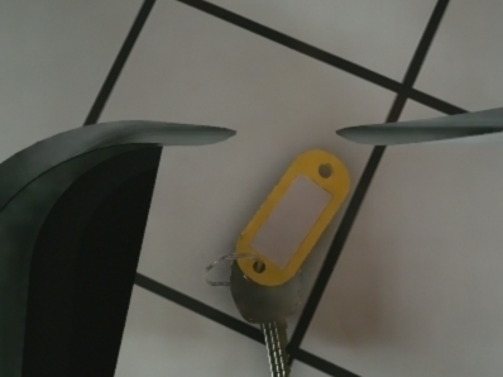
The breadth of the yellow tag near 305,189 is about 2 cm.
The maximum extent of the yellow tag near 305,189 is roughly 5 cm.
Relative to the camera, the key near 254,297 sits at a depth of 12 cm.
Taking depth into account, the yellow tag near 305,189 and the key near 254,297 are 4 cm apart.
